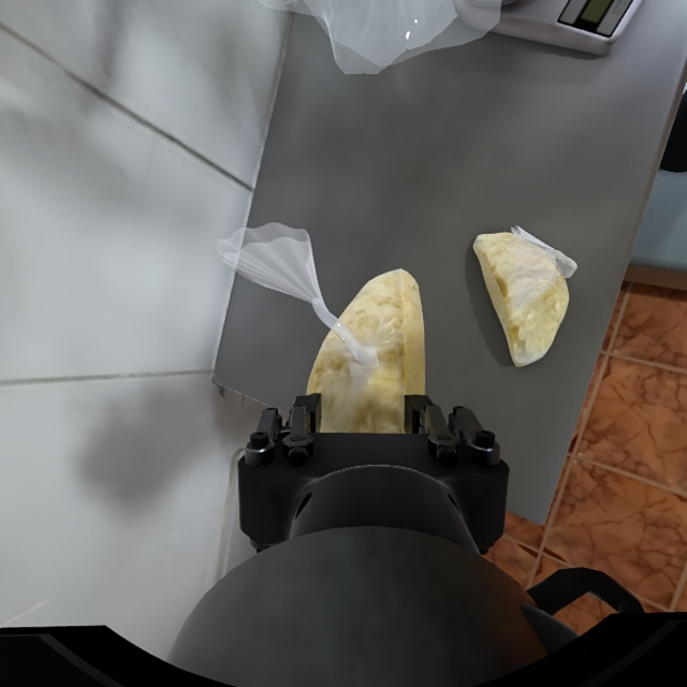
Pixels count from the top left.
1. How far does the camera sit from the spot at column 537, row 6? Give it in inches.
15.2 in
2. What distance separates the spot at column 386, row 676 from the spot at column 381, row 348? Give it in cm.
17.7 cm
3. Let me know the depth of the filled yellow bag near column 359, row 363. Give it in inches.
8.1 in
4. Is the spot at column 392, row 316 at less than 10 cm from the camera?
No
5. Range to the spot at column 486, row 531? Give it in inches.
4.4 in
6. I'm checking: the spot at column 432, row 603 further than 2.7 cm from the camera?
Yes
